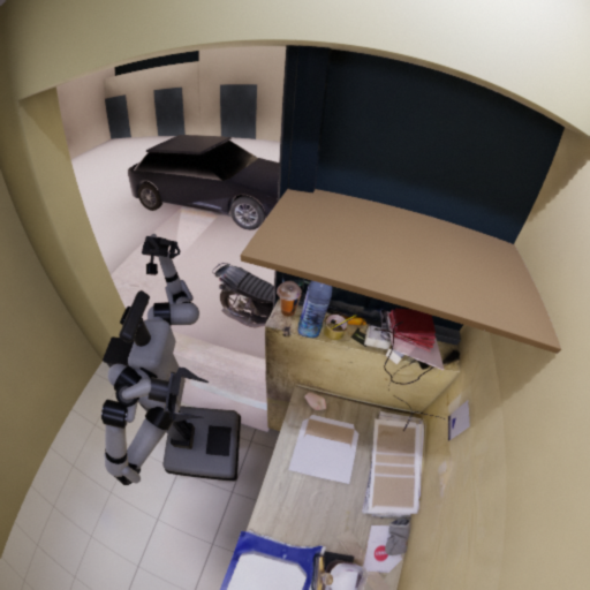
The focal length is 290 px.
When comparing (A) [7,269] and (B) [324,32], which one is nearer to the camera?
(B) [324,32]

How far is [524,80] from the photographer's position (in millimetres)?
338

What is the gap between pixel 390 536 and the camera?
2.735 feet

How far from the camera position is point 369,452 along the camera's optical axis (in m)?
1.108

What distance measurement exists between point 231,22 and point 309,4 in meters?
0.174

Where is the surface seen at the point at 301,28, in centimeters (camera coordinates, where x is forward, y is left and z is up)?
(41.1, -1.3, 53.7)

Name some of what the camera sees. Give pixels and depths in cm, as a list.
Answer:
- blue flat rectangle (274, 552): 78.2 cm
- white card (377, 560): 76.0 cm
- blue water bottle (323, 290): 90.3 cm
- clear domed cup lid (290, 294): 102.3 cm

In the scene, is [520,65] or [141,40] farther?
[141,40]

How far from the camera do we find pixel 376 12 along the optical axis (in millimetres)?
352

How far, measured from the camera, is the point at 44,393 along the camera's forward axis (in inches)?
58.63

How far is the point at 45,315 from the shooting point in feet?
4.822

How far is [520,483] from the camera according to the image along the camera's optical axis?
0.437 metres

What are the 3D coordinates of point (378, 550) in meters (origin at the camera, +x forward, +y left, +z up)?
(0.793, -0.327, -0.999)

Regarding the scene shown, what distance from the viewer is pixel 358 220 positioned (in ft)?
2.415

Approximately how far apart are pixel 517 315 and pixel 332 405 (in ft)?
3.066

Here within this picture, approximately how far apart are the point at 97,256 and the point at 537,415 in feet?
6.700

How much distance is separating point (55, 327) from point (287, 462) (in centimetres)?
182.0

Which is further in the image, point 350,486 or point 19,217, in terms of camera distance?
point 19,217
